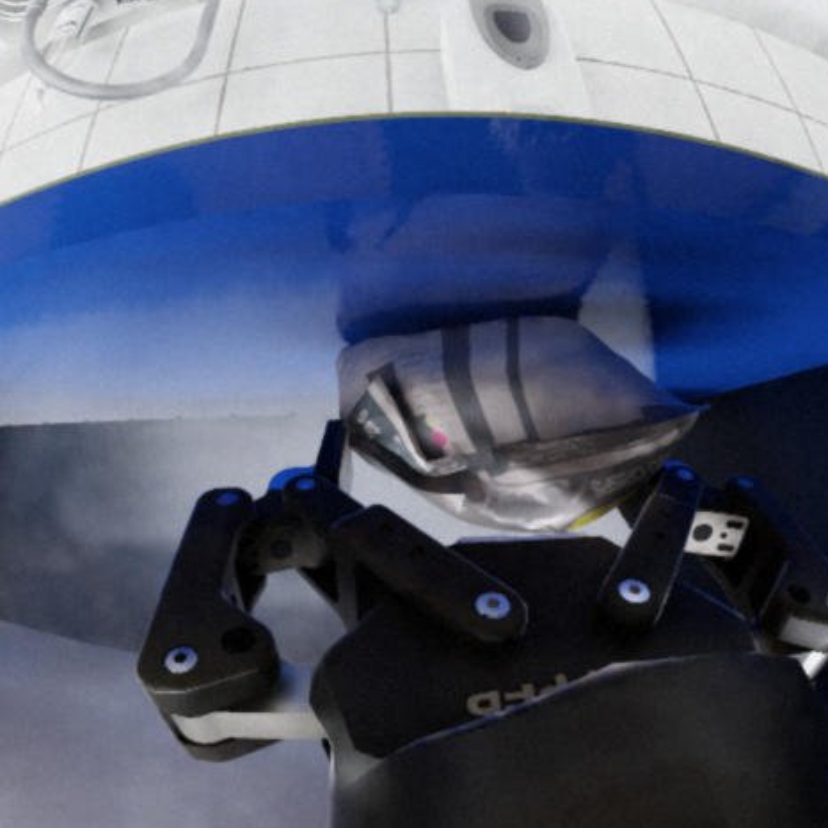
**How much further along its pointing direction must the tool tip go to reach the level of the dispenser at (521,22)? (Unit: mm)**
314

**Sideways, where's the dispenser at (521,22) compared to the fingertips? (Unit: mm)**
95 right

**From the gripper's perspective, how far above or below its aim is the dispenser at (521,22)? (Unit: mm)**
280 up

